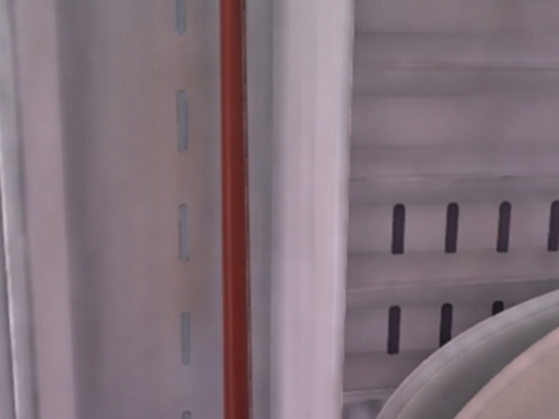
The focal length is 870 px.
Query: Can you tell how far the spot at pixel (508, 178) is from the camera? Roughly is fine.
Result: 21 centimeters
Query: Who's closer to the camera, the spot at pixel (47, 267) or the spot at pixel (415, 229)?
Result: the spot at pixel (47, 267)
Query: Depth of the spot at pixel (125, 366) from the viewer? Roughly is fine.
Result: 20 centimeters
